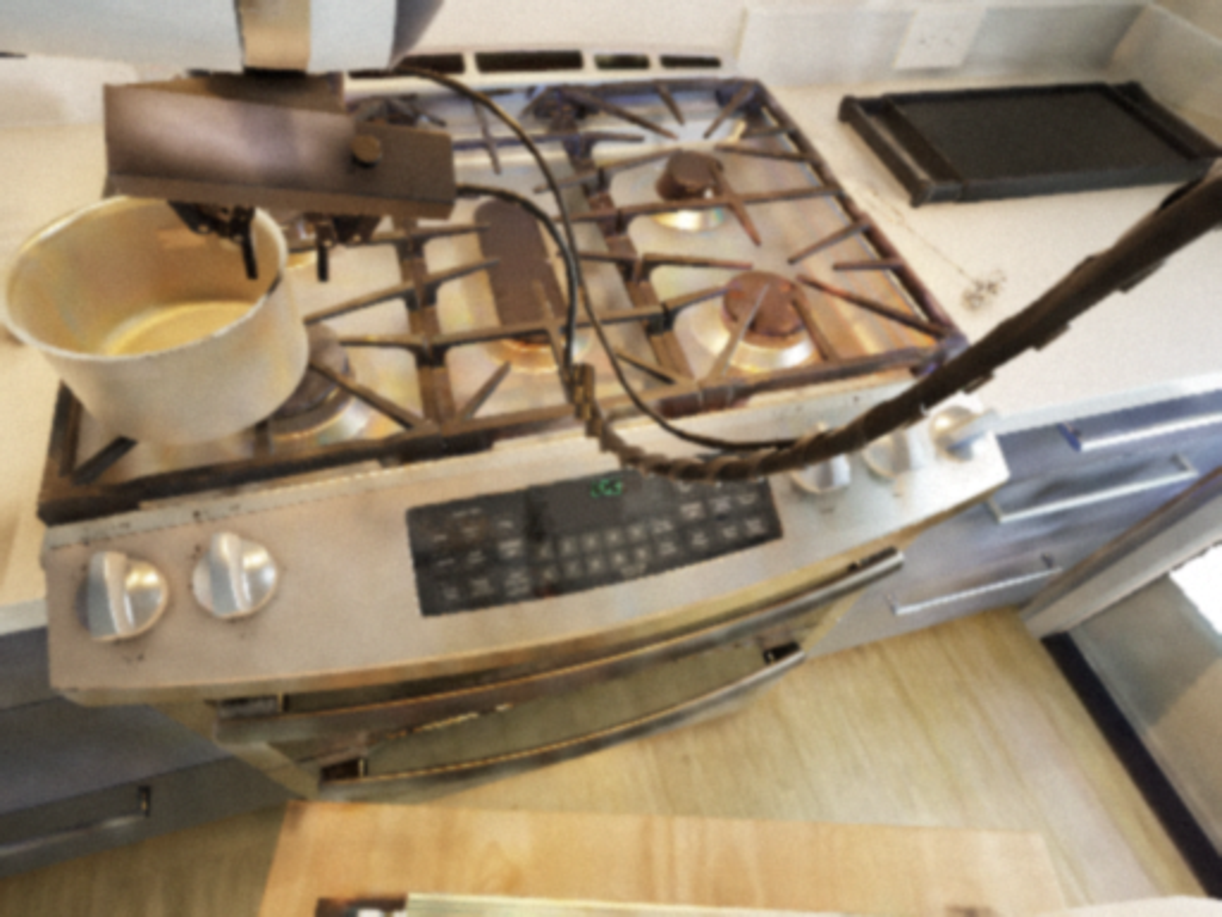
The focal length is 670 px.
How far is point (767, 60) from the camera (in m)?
0.949
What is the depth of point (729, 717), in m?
1.337
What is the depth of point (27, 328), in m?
0.431
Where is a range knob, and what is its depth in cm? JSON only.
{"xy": [118, 593], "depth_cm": 42.9}
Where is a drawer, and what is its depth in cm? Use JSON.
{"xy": [867, 617], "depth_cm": 121.8}
